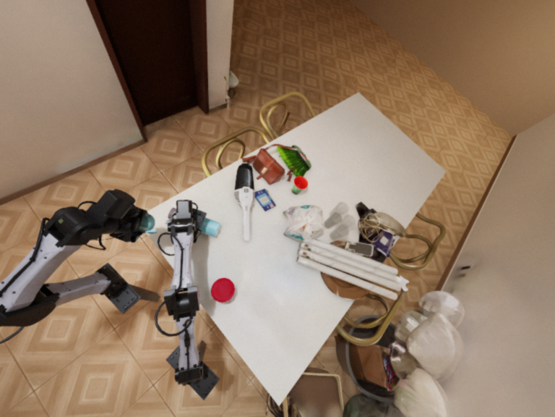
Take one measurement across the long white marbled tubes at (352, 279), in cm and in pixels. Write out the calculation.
Physical span ≈ 57.1 cm
Opposite edges: (297, 258), (397, 297)
Span in the image = √((397 - 297)² + (297 - 258)²) = 107 px
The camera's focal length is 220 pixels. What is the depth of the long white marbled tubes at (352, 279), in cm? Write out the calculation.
Depth = focal length · physical span / span in the image = 220 · 57.1 / 107 = 117.4 cm
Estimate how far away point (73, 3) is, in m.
1.08
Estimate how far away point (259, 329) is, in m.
0.98
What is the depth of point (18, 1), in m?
0.96
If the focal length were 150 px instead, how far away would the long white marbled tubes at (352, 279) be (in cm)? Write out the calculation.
Depth = focal length · physical span / span in the image = 150 · 57.1 / 107 = 80.0 cm
